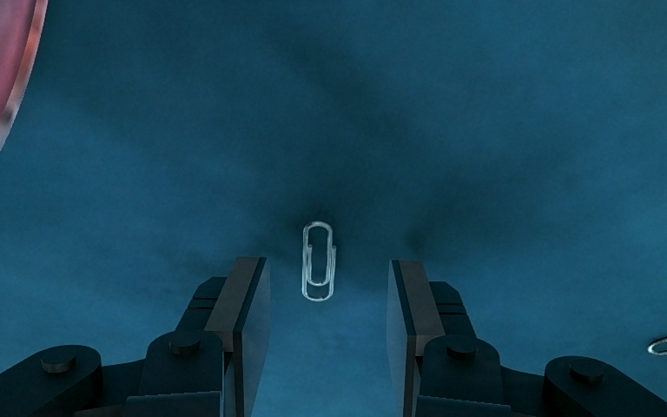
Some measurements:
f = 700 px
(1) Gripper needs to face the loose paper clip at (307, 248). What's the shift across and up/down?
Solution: Left by 0.5 centimeters, then up by 1.1 centimeters
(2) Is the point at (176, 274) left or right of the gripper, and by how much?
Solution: Left by 3.7 centimeters
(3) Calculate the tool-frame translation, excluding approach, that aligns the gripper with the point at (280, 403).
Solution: Left by 1.6 centimeters, then down by 5.4 centimeters
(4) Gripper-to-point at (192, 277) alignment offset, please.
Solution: Left by 3.3 centimeters, then up by 0.0 centimeters
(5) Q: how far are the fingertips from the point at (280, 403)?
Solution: 7.1 centimeters
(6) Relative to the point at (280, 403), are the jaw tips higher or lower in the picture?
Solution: Higher
